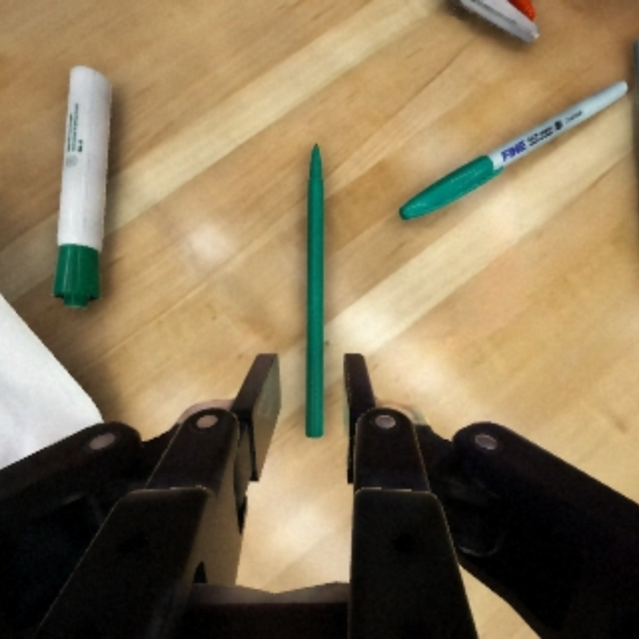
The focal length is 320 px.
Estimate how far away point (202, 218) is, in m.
0.17
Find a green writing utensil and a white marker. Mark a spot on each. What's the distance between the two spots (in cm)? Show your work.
Green writing utensil: pixel (316, 378), depth ≈ 14.8 cm
White marker: pixel (84, 100), depth ≈ 15.6 cm
Offset across the image ≈ 17.6 cm
Depth offset = 15.6 − 14.8 = 0.8 cm
Total distance = √(offset across the image² + depth offset²) = √(17.6² + 0.8²) = 17.6 cm
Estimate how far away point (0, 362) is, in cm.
13.9
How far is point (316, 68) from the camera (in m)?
0.18
